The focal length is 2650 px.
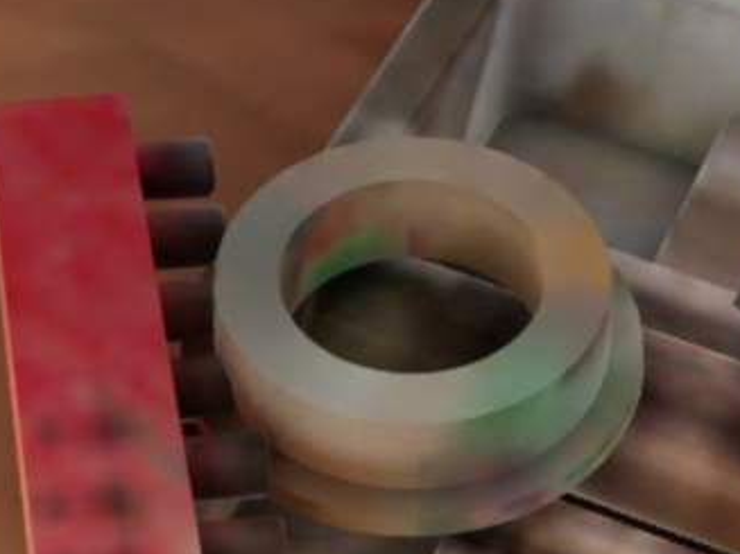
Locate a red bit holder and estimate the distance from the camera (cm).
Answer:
(102, 460), 21.5 cm

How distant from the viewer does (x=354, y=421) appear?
216 millimetres

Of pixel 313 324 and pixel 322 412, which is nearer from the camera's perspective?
pixel 322 412

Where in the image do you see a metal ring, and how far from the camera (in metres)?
(528, 457), 0.223 metres

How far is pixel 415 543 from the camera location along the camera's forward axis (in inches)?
9.56

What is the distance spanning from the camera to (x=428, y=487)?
0.22m

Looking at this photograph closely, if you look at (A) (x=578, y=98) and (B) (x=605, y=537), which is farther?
(A) (x=578, y=98)

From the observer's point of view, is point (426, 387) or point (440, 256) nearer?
point (426, 387)

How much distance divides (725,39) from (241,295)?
0.08 meters

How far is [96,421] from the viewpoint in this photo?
218 millimetres

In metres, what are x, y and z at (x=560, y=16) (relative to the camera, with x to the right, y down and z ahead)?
(0.021, -0.028, 0.287)

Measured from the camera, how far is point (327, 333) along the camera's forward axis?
0.800ft

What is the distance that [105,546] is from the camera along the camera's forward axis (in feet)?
0.68

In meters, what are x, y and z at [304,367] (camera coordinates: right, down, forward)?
(-0.005, 0.008, 0.220)

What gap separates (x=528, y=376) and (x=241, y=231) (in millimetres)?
30

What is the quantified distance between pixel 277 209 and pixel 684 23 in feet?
0.22

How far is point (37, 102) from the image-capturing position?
0.24 meters

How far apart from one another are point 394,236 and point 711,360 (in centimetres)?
3.1

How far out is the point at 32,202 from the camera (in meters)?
0.23
